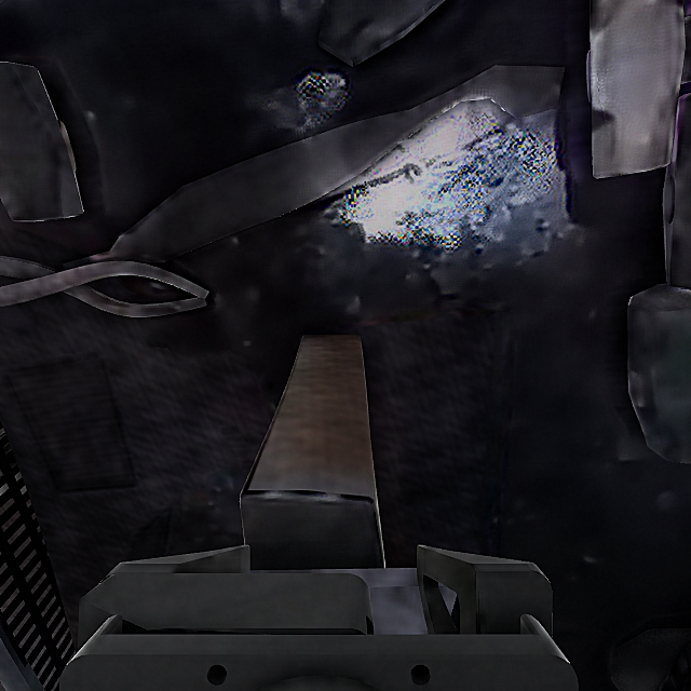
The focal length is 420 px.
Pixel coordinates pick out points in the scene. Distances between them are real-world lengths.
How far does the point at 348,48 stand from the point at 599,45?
182 millimetres

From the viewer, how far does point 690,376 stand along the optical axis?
360 millimetres

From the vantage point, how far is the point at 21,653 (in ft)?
1.60

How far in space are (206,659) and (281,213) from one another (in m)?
0.35

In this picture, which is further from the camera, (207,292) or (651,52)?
(207,292)

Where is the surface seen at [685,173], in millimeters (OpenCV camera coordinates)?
(261, -132, 320)

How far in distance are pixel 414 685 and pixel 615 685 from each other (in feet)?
2.23

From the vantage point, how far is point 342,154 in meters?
0.36

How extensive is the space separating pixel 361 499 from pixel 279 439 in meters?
0.06

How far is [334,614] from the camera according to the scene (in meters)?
0.09

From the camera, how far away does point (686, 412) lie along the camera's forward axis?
0.38 metres

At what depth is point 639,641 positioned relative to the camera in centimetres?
50.5

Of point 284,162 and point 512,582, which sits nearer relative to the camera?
point 512,582

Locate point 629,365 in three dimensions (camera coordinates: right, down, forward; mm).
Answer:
(268, 19, 392)

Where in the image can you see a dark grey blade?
[199, 203]

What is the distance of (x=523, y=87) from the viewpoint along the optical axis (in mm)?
343

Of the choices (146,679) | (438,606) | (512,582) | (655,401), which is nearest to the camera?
(146,679)

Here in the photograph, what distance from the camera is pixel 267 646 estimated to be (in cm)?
8.4
